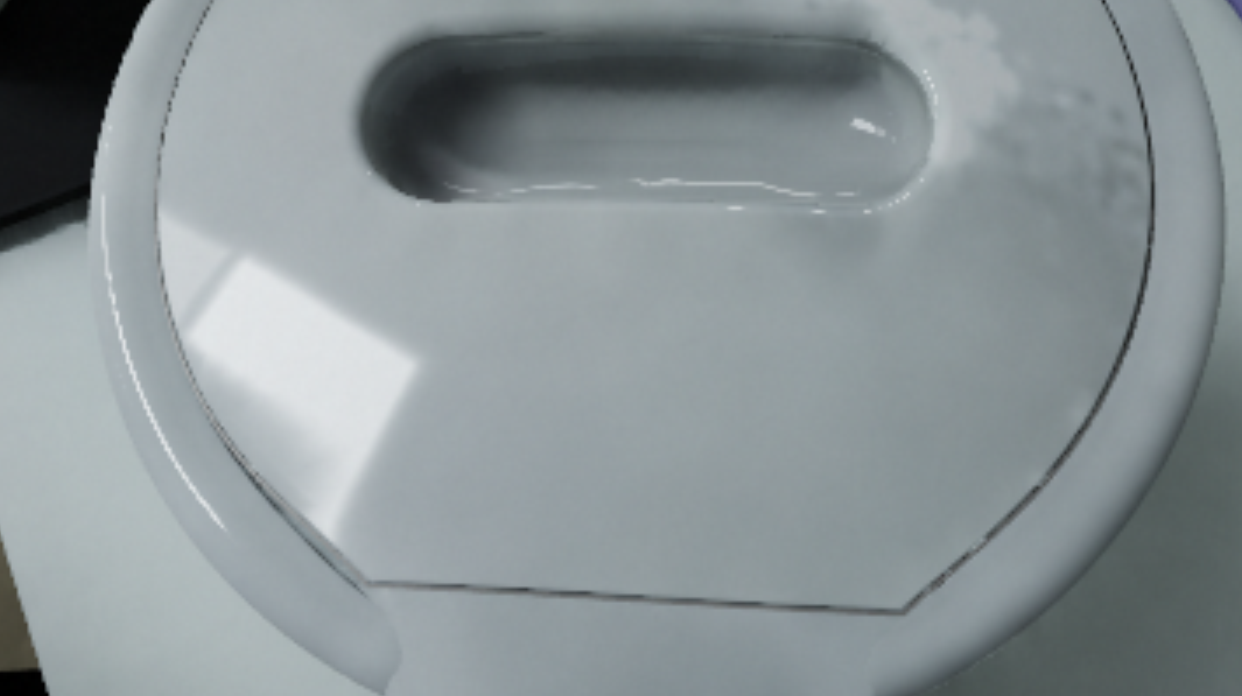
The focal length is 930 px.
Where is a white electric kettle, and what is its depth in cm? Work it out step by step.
Location: (816, 400)
Edge pixels: (122, 416), (1185, 416)
Span in pixels = 1185 - 122 = 1063 px
Real span ~ 10.4 cm
Depth = focal length * real span / span in pixels = 930 * 10.4 / 1063 = 9.1 cm
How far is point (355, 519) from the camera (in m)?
0.089
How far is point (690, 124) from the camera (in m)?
0.105
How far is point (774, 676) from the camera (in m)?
0.085
